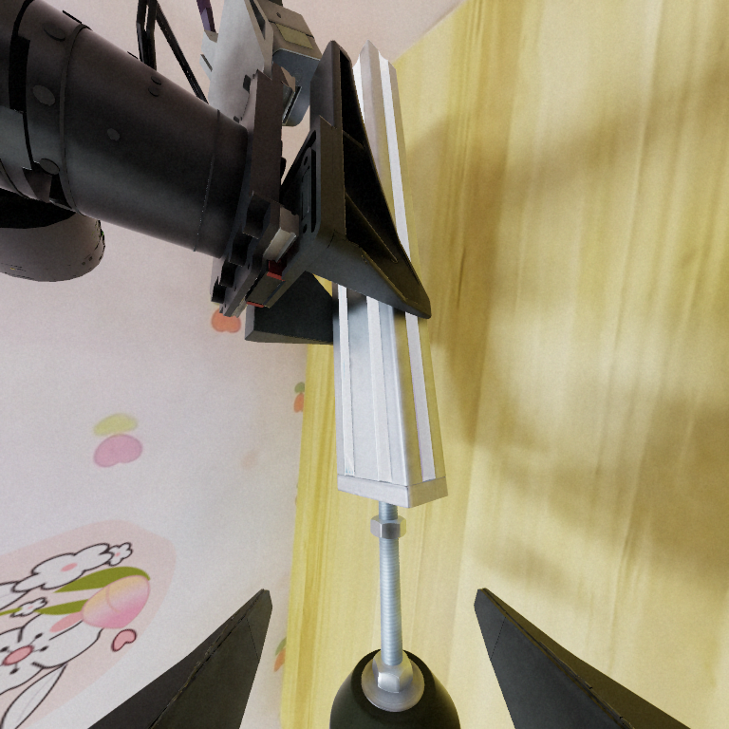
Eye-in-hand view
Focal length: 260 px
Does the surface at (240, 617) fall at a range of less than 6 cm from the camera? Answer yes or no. No
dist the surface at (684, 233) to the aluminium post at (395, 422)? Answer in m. 0.207
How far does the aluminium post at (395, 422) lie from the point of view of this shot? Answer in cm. 12.4
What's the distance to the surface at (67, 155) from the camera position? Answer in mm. 79
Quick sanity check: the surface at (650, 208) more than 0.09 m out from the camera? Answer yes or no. Yes
